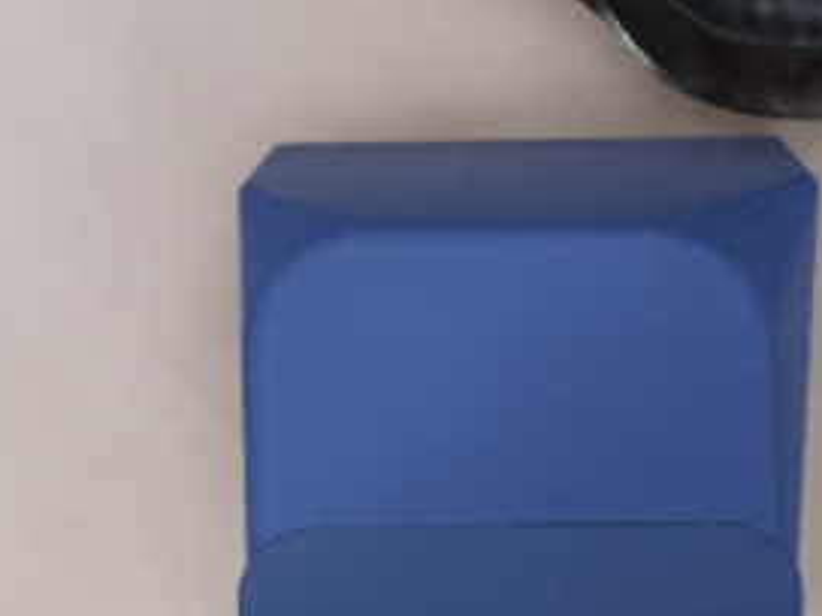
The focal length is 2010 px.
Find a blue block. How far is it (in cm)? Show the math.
Position in the image: (611, 327)
Edges: (244, 458), (803, 458)
Size in pixels = 803 - 244 = 559 px
True size ≈ 6.0 cm
Distance = focal length * true size / size in pixels = 2010 * 6.0 / 559 = 21.6 cm
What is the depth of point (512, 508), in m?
0.215
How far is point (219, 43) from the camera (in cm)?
25.2
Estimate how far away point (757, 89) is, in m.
0.243
